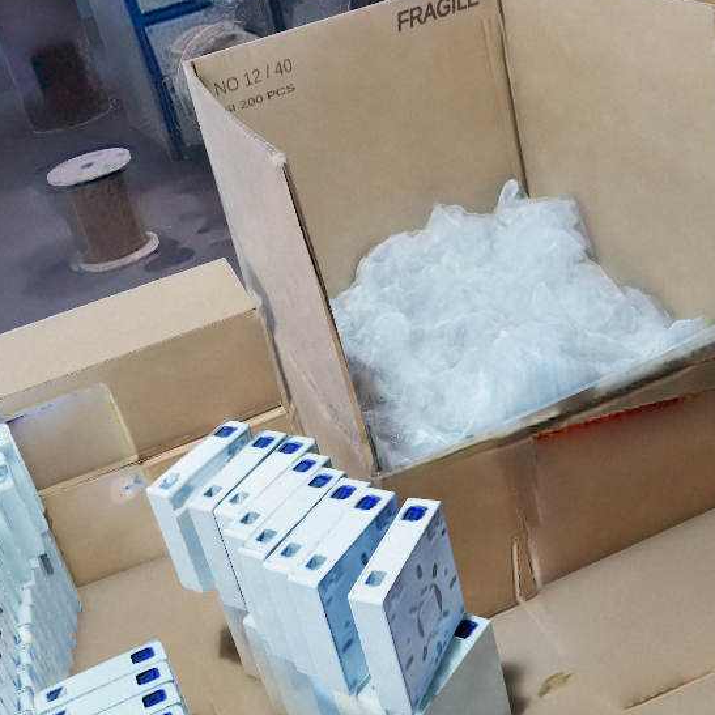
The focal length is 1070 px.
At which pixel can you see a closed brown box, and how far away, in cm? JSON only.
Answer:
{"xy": [86, 407], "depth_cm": 85.1}

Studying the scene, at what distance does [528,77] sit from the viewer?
922 mm

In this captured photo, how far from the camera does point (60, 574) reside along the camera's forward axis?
85.9cm

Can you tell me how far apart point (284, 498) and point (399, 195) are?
380 mm

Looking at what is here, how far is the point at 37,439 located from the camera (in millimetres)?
849

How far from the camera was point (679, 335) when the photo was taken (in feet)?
2.468

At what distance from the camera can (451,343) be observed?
81.4 cm

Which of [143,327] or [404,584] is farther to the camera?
[143,327]

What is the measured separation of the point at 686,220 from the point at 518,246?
0.163m

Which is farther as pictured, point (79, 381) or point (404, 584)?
point (79, 381)

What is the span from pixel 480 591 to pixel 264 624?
0.616ft

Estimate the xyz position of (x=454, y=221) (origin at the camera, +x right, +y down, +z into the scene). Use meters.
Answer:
(0.084, -0.118, 0.934)

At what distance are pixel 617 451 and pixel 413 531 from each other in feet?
0.733

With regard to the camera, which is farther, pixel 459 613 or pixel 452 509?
pixel 452 509

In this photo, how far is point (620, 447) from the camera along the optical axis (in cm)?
76.1

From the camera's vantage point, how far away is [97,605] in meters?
0.883

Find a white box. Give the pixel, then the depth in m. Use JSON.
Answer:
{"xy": [416, 620], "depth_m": 0.596}

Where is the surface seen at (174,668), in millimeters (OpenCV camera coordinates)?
(-136, 232, 799)

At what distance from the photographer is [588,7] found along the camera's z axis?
800 mm
